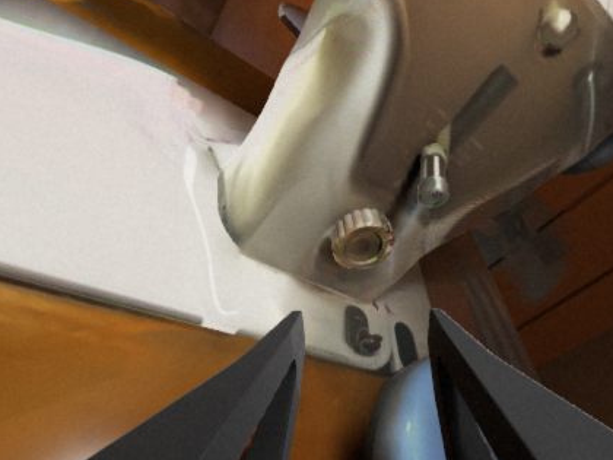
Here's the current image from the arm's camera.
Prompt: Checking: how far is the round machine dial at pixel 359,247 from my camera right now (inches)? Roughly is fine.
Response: 6 in.

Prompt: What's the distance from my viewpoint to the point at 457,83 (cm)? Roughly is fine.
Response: 12 cm.

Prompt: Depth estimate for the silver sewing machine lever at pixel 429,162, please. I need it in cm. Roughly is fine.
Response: 13 cm.

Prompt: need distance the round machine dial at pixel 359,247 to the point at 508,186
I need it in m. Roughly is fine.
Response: 0.07 m.

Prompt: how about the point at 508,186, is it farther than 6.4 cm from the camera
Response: Yep.

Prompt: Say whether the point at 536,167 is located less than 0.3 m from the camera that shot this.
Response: Yep.

